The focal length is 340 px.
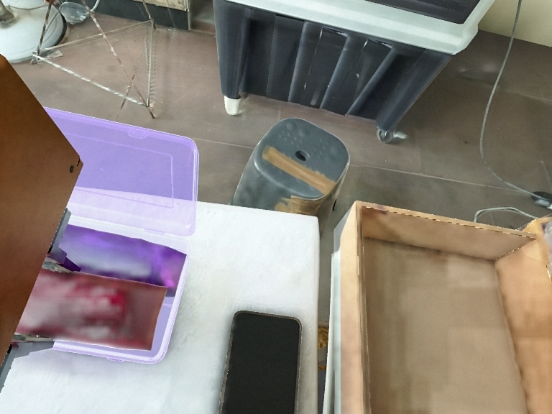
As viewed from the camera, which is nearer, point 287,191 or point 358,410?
point 358,410

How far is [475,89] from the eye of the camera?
1642 mm

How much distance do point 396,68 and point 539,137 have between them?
953 millimetres

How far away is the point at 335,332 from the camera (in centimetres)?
36.4

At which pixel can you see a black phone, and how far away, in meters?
[262,389], 0.310 meters

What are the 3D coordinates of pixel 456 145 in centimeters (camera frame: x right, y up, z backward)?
(75.3, 25.7, -143.6)

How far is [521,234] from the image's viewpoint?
1.233 feet

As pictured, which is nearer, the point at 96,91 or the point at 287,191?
the point at 287,191

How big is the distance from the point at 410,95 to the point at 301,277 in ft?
3.22

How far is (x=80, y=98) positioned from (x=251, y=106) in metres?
0.62

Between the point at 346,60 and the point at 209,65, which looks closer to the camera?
the point at 346,60

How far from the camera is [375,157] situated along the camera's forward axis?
4.351ft

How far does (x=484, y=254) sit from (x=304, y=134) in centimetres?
65.9

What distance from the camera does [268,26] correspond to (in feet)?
3.26

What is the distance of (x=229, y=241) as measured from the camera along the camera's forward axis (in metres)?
0.38

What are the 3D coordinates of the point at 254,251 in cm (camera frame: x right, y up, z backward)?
(-2.4, -4.9, -38.3)

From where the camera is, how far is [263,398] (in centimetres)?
30.7

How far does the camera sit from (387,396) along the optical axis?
341 millimetres
